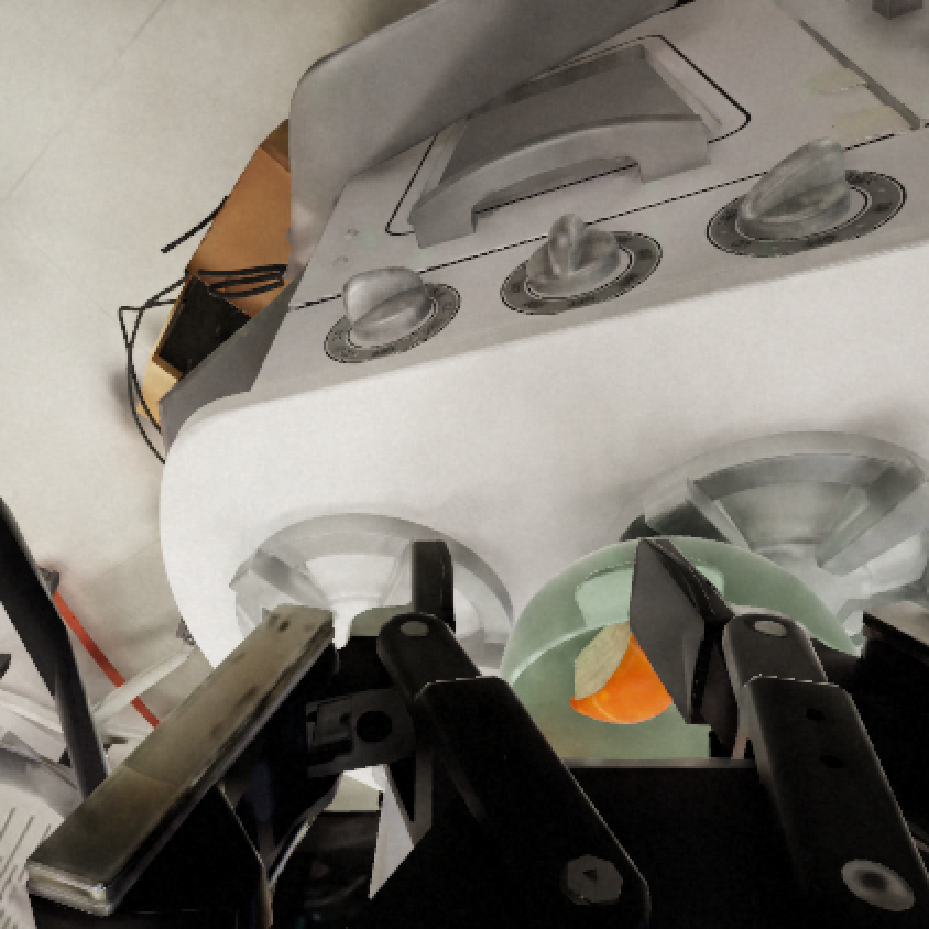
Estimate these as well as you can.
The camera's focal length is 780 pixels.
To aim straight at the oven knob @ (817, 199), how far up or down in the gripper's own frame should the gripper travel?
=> 77 millimeters up.
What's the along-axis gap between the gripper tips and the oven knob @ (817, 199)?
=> 123 millimeters.
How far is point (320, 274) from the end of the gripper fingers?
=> 260 millimeters.
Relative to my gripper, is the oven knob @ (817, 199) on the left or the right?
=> Right.
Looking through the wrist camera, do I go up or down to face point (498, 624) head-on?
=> Down.
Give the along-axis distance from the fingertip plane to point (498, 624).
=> 149 millimeters.
